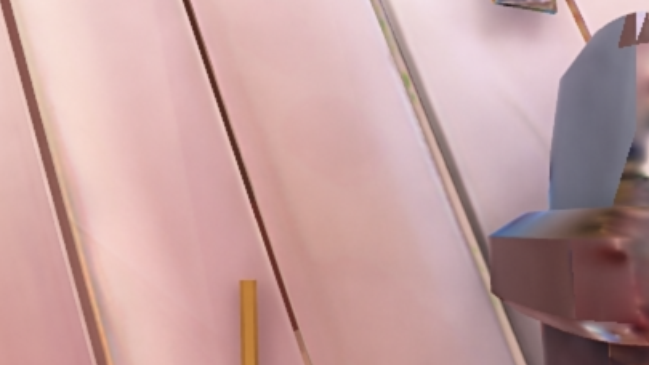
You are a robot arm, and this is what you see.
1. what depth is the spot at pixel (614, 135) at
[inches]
Approximately 6.1 inches.
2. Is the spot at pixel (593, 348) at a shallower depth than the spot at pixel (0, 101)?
Yes.
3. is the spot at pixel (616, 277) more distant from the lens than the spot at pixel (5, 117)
No.
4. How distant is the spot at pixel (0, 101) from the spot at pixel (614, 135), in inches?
Approximately 8.5 inches.
